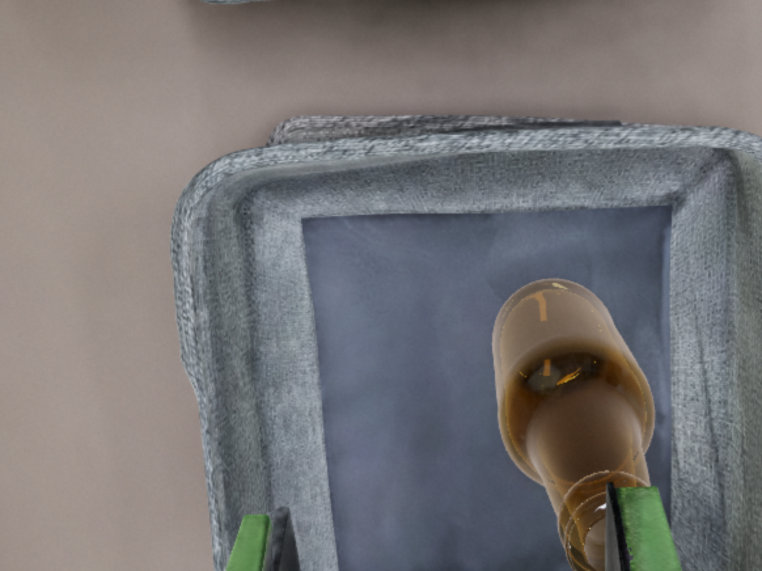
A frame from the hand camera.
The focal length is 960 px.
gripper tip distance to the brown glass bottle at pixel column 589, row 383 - 15 cm
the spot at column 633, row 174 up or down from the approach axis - Down
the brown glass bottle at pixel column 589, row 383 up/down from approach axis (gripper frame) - Down by 5 cm
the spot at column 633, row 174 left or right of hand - Right
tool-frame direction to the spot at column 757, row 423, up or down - Down
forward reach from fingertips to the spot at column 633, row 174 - 26 cm
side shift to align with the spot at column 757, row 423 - Right by 12 cm
